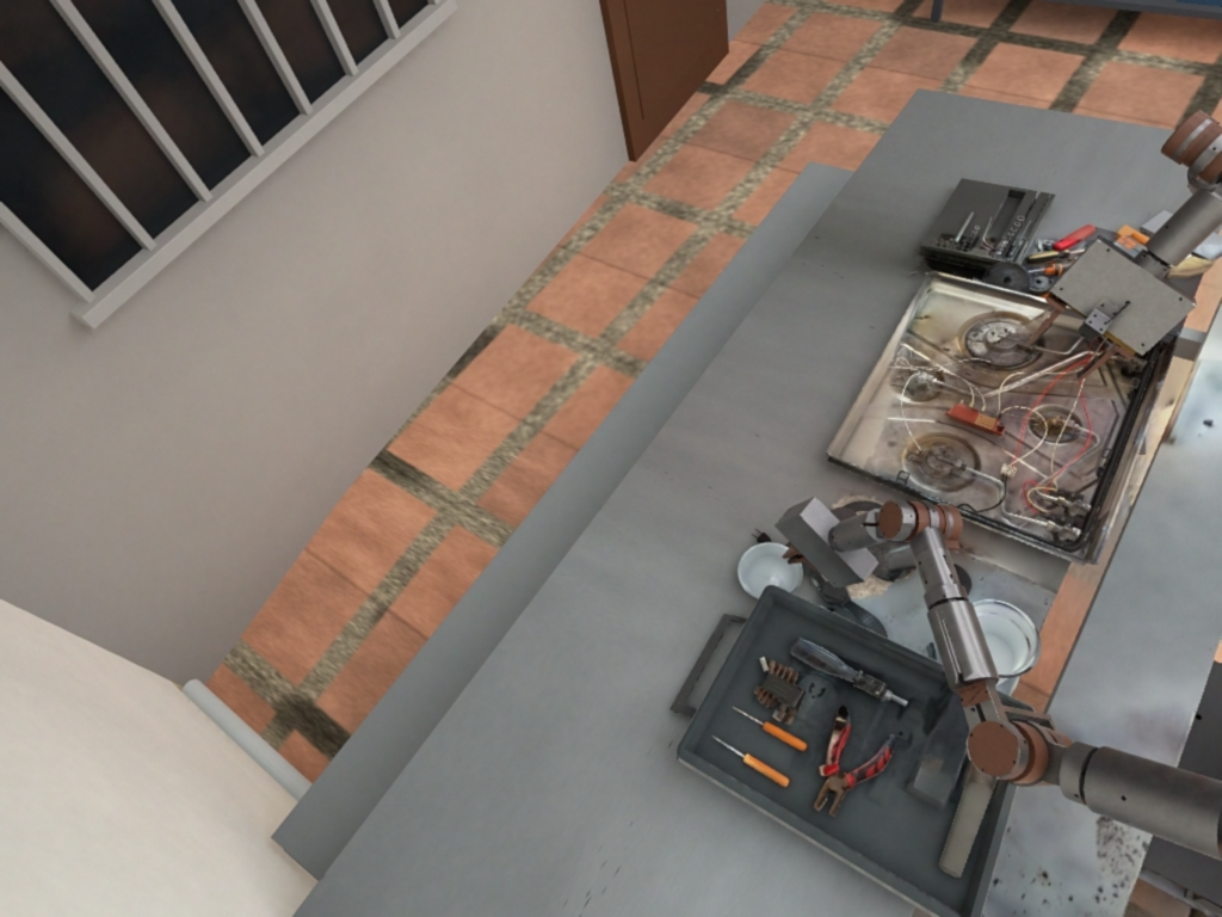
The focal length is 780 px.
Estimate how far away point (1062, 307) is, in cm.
105.6
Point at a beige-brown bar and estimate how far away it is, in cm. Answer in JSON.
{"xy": [960, 842], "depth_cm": 105.6}
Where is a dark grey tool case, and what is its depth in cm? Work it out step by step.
Pixel: (989, 214)
Endpoints: (938, 217), (1036, 235)
Size in pixels = √((1036 − 938)² + (235 − 217)²) = 100 px
Actual size ≈ 20.8 cm
Depth = focal length × actual size ÷ size in pixels = 780 × 20.8 ÷ 100 = 162.2 cm
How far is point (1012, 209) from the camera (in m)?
1.77
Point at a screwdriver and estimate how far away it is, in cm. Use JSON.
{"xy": [869, 684], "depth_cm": 118.7}
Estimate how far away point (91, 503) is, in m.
2.02
